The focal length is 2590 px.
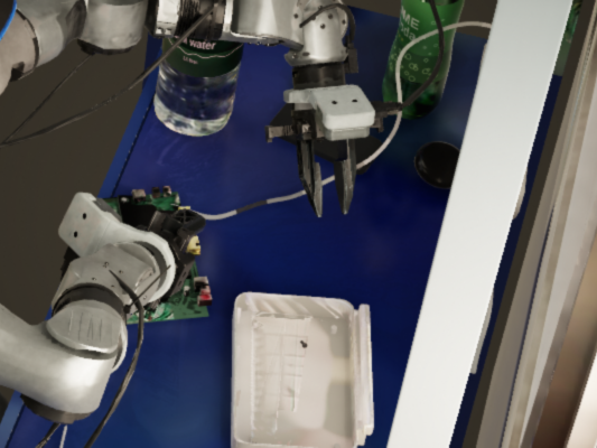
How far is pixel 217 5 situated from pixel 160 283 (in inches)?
10.73

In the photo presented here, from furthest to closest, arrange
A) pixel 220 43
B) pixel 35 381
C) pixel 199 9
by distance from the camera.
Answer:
1. pixel 220 43
2. pixel 199 9
3. pixel 35 381

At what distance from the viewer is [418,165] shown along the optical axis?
2.62m

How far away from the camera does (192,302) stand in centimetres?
248.4

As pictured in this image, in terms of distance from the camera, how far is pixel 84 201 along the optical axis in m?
2.31

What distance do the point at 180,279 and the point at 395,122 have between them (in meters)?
0.40

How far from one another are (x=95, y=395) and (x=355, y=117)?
1.424 feet

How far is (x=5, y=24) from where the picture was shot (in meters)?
2.02

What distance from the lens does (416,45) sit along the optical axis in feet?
8.60

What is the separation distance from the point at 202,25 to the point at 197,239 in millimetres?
247

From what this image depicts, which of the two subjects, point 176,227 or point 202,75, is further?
point 202,75

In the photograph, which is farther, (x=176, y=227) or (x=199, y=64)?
(x=199, y=64)

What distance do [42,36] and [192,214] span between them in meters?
0.21

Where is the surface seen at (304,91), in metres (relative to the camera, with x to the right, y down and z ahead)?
(0.005, -0.123, 2.392)

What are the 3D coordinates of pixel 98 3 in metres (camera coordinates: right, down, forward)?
(-0.182, -0.199, 2.344)

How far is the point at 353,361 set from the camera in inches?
95.74

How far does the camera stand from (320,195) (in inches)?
95.14

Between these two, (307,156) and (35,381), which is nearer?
(35,381)

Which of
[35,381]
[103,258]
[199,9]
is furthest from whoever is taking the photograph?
[199,9]

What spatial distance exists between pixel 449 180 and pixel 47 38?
507 mm

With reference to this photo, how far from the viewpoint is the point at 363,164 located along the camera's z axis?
2614 mm

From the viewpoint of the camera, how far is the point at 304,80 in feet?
7.90

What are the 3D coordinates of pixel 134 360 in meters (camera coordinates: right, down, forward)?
(-0.134, 0.111, 2.118)
